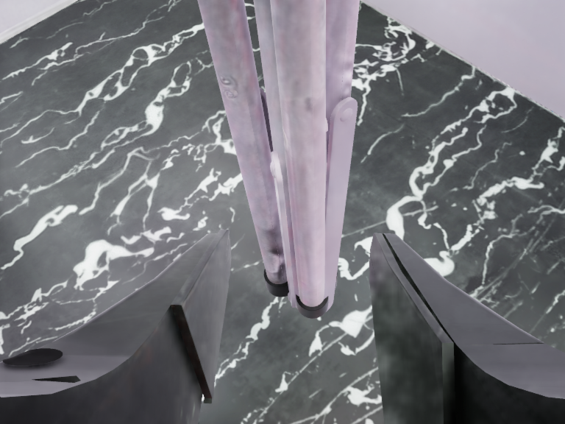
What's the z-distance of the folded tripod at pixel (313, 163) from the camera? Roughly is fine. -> 19 cm
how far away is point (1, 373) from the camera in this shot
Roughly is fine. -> 7 cm
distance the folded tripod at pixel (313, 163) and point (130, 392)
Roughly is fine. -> 12 cm
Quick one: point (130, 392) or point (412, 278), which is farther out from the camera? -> point (412, 278)
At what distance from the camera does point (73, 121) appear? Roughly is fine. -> 50 cm
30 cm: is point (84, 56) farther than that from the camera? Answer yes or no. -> yes
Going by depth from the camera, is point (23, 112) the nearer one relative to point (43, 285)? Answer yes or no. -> no
